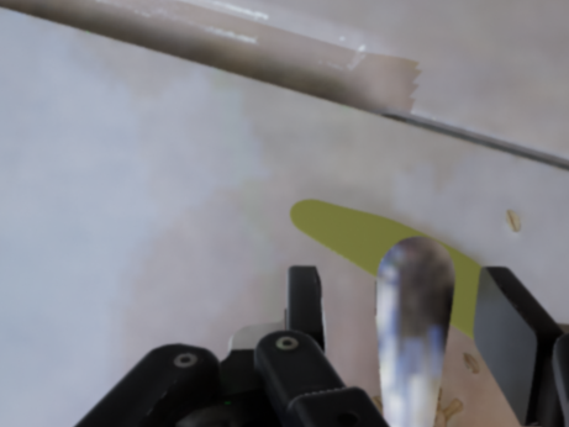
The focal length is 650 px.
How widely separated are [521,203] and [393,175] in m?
0.047

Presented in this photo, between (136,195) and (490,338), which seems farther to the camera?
(136,195)

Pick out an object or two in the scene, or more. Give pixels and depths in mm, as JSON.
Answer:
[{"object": "metal spoon", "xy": [404, 336], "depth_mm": 148}]

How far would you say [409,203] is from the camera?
0.233 m

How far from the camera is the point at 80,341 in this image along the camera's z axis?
20.4 cm

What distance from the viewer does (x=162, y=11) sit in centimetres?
26.0

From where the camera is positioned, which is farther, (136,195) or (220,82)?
(220,82)

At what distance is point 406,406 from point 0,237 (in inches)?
5.57

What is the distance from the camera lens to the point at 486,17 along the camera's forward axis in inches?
10.31

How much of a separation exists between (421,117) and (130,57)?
0.112 meters

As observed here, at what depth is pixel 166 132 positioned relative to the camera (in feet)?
0.762

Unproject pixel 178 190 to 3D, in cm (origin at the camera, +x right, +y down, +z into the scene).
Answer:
(-3.7, -0.8, 22.5)

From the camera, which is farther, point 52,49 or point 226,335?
point 52,49

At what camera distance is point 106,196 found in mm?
221

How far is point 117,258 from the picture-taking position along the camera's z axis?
214 mm

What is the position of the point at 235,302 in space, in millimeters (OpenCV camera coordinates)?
(-16, 29, 213)

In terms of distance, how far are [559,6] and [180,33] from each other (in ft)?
0.501

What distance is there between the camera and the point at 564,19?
26.4 centimetres
